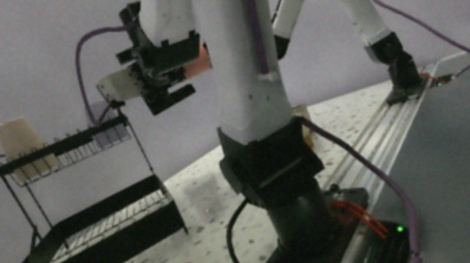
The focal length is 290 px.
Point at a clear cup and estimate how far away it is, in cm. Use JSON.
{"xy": [207, 199], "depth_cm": 49.7}
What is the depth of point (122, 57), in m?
0.564
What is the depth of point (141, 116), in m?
1.077
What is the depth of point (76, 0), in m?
1.012
